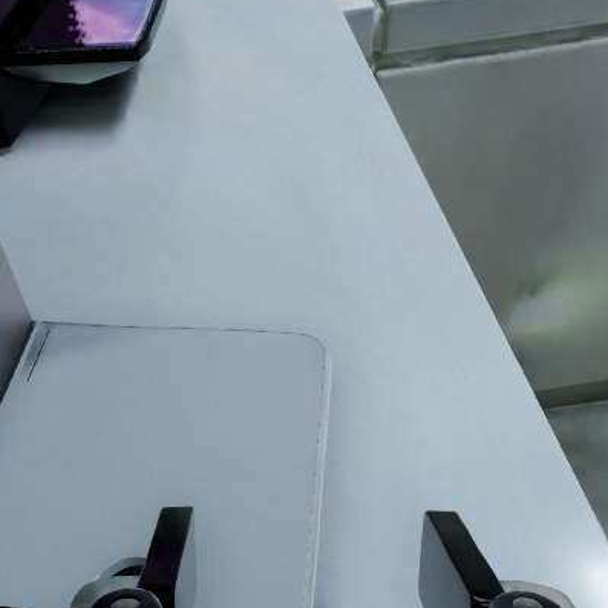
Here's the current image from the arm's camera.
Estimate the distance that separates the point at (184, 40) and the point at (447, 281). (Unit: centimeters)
It's about 22.6 cm.

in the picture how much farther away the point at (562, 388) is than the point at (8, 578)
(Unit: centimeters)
Around 109.1 cm, I think.

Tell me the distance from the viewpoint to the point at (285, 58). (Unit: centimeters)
I'd estimate 41.3 cm.

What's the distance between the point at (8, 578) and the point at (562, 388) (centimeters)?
Looks like 120.0 cm.

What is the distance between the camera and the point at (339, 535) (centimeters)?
Looks like 21.6 cm.

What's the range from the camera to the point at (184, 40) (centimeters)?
Roughly 43.1 cm.

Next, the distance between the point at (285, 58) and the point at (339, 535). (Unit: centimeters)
Somewhere around 27.5 cm.

